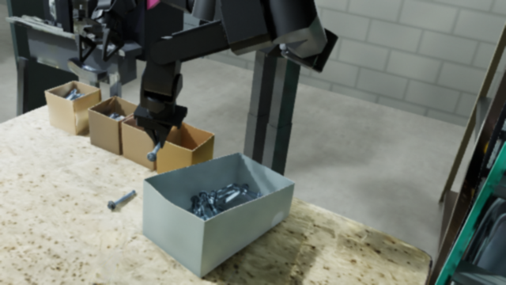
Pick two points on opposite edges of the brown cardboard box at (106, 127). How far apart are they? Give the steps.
True size ≈ 15.7 cm
Opposite edges: (100, 147), (116, 96)
Size in pixels = √((116 − 100)² + (147 − 96)²) = 53 px
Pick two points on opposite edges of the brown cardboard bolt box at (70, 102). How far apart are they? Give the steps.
True size ≈ 15.2 cm
Opposite edges: (59, 128), (79, 82)
Size in pixels = √((79 − 59)² + (128 − 82)²) = 50 px
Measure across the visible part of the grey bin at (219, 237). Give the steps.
True size ≈ 32.2 cm
Opposite edges: (153, 242), (262, 165)
Size in pixels = √((262 − 153)² + (242 − 165)²) = 133 px
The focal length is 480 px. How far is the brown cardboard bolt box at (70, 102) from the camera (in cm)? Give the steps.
Distance from the camera = focal length × true size ÷ size in pixels = 480 × 15.2 ÷ 50 = 145.9 cm
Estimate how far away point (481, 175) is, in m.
1.650
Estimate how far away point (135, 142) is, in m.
1.243
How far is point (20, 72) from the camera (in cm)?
221.9
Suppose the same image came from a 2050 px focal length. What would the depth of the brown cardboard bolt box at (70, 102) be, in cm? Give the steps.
Distance from the camera = focal length × true size ÷ size in pixels = 2050 × 15.2 ÷ 50 = 623.2 cm
